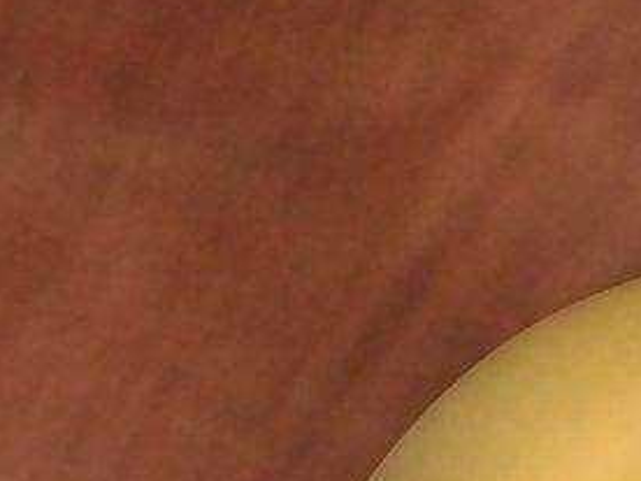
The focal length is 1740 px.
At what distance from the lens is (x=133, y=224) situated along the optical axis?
0.499 feet

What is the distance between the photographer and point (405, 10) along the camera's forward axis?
0.462 feet

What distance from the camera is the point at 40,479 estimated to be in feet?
0.551

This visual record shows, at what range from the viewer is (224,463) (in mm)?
167

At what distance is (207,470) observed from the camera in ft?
0.548

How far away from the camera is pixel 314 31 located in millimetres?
142

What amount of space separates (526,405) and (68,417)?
0.081 meters

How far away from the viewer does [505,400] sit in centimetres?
9.3

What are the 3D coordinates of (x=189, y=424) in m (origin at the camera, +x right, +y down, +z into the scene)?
(-0.012, 0.017, 0.164)

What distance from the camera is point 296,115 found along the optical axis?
14.6 centimetres

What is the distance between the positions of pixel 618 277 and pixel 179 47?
0.144 feet

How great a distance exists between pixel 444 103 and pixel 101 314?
3.7cm

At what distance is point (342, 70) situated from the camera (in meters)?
0.144

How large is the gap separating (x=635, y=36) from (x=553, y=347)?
56mm

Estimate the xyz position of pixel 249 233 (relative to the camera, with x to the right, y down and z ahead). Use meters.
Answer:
(-0.006, -0.001, 0.152)

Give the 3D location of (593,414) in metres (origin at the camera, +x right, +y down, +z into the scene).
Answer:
(0.014, 0.009, 0.089)
